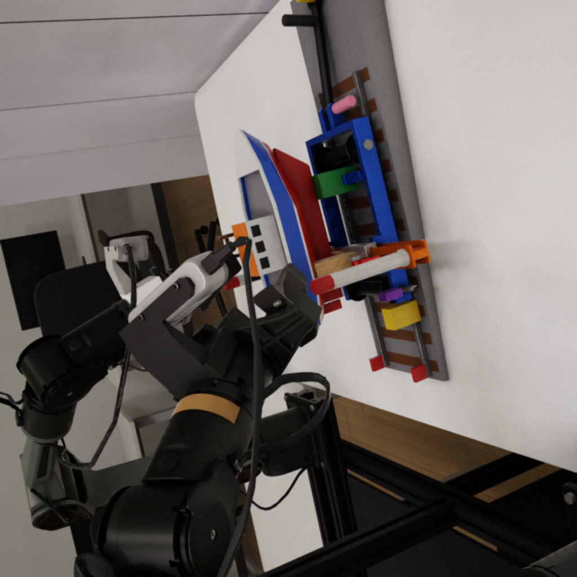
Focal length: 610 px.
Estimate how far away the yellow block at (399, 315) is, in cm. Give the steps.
Actual size ≈ 4.1 cm
Endpoints: (384, 320), (418, 310)
Size in the image = √((418 - 384)² + (320 - 310)²) = 35 px
Depth = focal length · actual size / size in the image = 610 · 4.1 / 35 = 71.5 cm
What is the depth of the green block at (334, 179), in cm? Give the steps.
Actual size ≈ 2.8 cm
Endpoints: (332, 170), (339, 194)
Size in the image = √((339 - 332)² + (194 - 170)²) = 25 px
Depth = focal length · actual size / size in the image = 610 · 2.8 / 25 = 68.3 cm
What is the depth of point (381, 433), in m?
2.441
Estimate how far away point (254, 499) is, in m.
1.581
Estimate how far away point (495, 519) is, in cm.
69.2
